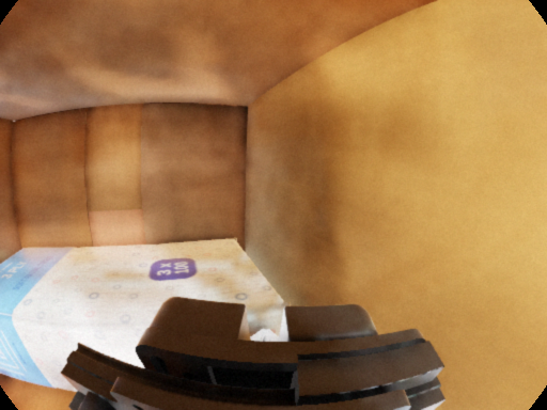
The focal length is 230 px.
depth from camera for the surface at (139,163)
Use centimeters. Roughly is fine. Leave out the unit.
23
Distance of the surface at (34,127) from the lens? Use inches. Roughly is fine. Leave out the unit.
6
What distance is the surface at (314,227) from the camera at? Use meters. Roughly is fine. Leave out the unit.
0.14
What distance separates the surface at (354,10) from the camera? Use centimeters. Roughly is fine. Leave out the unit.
7
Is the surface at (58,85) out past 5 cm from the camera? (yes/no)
yes
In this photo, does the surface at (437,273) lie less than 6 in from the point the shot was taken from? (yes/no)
yes
